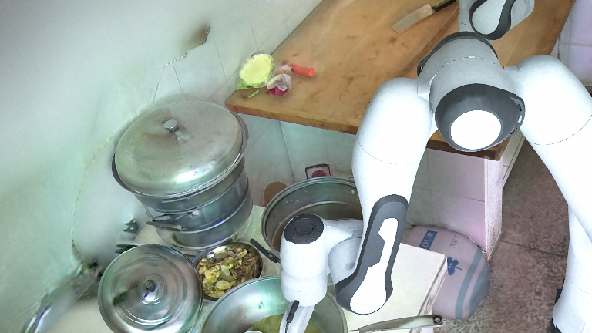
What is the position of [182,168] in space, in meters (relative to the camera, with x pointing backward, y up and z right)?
(-1.603, -0.005, -0.271)

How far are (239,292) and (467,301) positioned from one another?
987 mm

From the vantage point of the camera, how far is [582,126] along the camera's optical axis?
0.967m

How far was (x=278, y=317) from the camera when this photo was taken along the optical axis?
159.8 centimetres

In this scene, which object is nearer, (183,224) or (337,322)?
(337,322)

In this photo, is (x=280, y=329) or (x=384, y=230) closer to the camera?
(x=384, y=230)

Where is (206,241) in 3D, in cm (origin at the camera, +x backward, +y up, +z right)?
(-176.9, -19.8, -23.6)

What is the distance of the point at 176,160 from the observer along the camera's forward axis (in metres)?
1.612

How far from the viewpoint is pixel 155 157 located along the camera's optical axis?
5.352 feet

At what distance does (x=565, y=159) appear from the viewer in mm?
1002

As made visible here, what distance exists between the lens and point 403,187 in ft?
3.477

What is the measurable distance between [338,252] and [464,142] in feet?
1.168

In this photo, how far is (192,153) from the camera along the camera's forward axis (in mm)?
1621

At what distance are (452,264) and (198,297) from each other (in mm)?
1031

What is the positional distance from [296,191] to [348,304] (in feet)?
2.045

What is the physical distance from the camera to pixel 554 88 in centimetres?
94.0

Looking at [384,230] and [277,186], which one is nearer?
[384,230]
